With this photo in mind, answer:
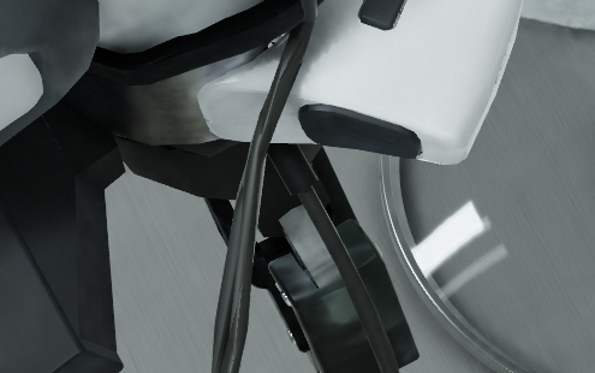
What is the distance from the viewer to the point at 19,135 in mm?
1069

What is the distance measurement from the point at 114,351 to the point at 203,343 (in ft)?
2.269

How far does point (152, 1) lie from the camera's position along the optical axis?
0.989m

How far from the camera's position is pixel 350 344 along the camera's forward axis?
1.137 m

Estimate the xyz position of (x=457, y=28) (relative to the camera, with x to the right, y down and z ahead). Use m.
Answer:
(0.040, -0.039, 1.040)

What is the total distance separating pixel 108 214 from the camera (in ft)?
5.855

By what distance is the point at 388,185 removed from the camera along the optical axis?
1768 mm

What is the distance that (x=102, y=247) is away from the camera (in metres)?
1.069

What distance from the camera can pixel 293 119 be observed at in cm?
104.6

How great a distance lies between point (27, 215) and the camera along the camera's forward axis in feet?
3.472

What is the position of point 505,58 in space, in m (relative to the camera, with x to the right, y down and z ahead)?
(0.052, -0.032, 1.049)

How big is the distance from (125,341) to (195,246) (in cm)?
5.3

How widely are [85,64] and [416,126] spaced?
9.2cm

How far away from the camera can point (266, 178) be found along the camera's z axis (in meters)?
1.107

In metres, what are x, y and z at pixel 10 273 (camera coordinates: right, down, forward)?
(-0.072, 0.022, 1.053)
